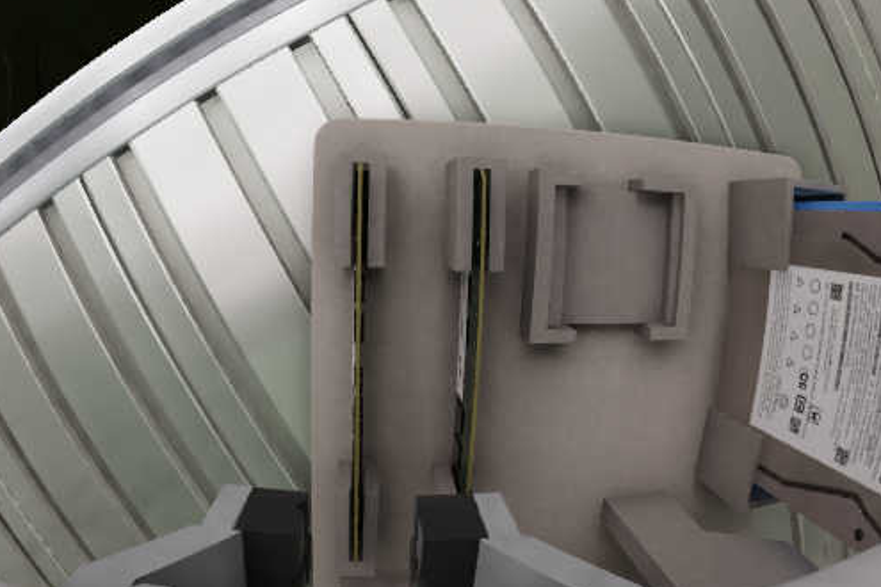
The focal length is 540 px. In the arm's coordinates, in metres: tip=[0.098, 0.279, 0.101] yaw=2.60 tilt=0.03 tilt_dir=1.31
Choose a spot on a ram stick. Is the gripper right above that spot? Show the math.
Ram stick: pixel (358, 289)
Going straight down, the gripper lands at: (364, 369)
Error right in the picture ≈ -0.002 m
Error up in the picture ≈ 0.033 m
Picture right, in the arm's axes = (cos(yaw), sin(yaw)) = (cos(2.60), sin(2.60)) = (-0.857, 0.516)
Picture up, in the arm's axes = (-sin(yaw), cos(yaw)) = (-0.516, -0.857)
Move = error right · picture right + error up · picture up = -0.002 · (-0.857, 0.516) + 0.033 · (-0.516, -0.857) = (-0.015, -0.029) m
Goal = tip + move = (0.098, 0.279) + (-0.015, -0.029) = (0.083, 0.250) m
Distance to move = √((-0.015)² + (-0.029)²) = 0.033 m
Lined up (within 0.02 m)? 0.033 ≥ 0.02, so no
